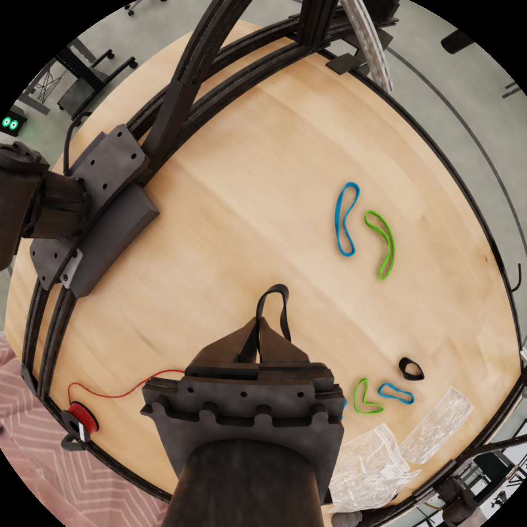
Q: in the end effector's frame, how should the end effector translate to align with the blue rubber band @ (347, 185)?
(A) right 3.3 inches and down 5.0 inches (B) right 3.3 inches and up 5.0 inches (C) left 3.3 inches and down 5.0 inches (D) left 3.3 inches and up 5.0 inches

B

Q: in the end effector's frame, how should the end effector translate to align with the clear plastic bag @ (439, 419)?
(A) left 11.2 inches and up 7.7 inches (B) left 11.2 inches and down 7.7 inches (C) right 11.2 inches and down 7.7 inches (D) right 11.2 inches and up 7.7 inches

C

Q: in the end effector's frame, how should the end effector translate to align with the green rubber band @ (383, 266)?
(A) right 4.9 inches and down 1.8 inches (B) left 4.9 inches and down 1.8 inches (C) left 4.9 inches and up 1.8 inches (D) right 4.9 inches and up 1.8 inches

D

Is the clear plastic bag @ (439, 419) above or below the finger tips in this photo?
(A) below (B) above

A

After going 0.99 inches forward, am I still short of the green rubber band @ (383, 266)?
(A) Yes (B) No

A

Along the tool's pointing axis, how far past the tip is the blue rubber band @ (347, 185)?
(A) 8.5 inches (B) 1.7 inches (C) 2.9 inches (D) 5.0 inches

B

